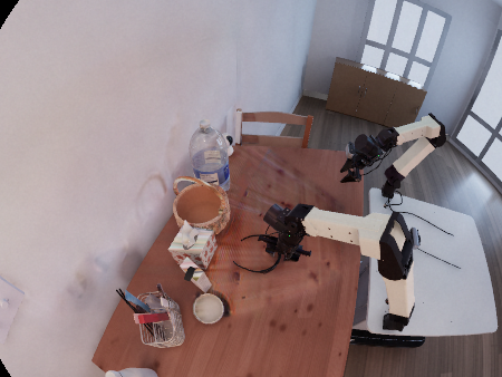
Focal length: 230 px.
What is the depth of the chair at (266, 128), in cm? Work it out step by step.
Real span ≈ 40.6 cm
Edge pixels: (235, 126), (309, 132)
Apparent span = √((309 - 235)² + (132 - 126)²) = 74 px
Depth = focal length · real span / apparent span = 230 · 40.6 / 74 = 126.2 cm
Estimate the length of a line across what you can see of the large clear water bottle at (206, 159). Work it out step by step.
Real span ≈ 14.3 cm
Edge pixels: (190, 161), (228, 157)
Apparent span = √((228 - 190)² + (161 - 157)²) = 38 px
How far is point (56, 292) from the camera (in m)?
0.32
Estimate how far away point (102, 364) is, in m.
0.41
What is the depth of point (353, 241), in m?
0.45
